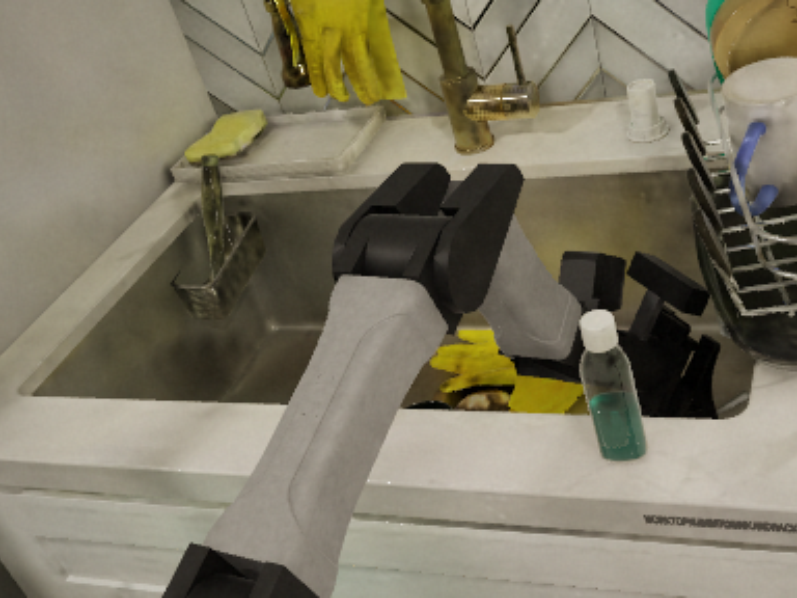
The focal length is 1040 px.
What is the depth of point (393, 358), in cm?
63.8
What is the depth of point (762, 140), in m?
0.834
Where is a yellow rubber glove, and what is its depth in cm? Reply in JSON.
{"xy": [345, 32], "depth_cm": 117.4}
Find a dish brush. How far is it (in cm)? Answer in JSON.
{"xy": [214, 216], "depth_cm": 130.2}
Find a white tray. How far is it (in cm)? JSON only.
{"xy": [283, 142], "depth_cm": 136.7}
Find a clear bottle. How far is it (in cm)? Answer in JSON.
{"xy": [607, 422], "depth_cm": 72.5}
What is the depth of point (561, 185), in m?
1.173
